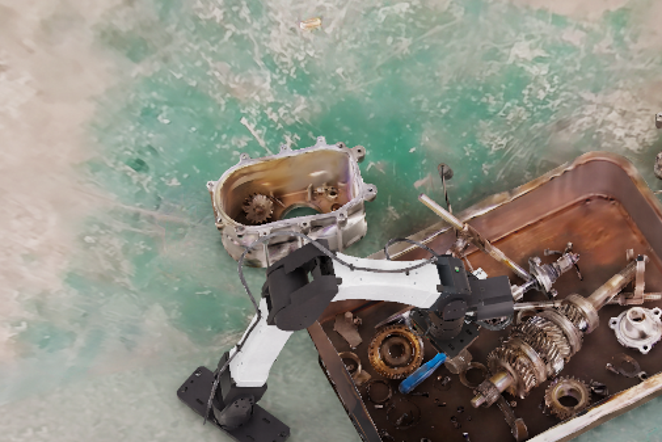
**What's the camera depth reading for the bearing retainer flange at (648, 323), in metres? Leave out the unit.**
3.38

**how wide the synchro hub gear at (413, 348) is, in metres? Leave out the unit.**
0.09

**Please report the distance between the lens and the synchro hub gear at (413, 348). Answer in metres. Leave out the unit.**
3.39

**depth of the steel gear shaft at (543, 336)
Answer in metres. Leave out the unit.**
3.32

